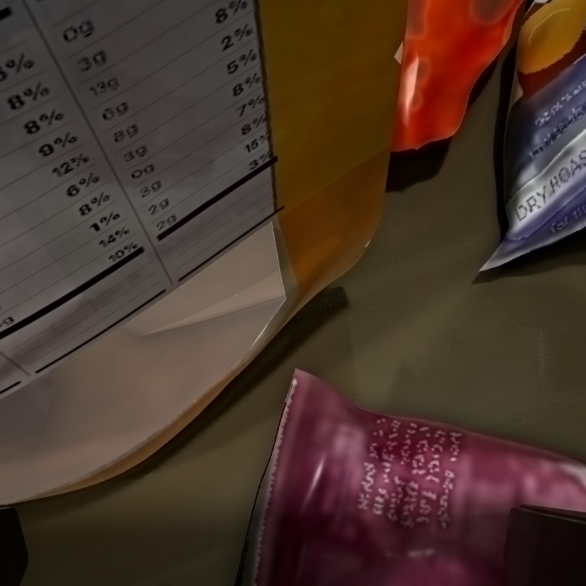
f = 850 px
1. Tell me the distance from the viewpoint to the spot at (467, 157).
Somewhere near 0.234 meters.
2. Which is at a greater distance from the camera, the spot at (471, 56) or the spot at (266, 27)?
It's the spot at (471, 56).
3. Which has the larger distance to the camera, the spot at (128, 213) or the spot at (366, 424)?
The spot at (366, 424) is the more distant one.
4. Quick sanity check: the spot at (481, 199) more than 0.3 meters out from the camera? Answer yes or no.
No.
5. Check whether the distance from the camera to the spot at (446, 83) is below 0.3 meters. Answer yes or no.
Yes.
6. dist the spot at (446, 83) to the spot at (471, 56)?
Just about 0.013 meters.
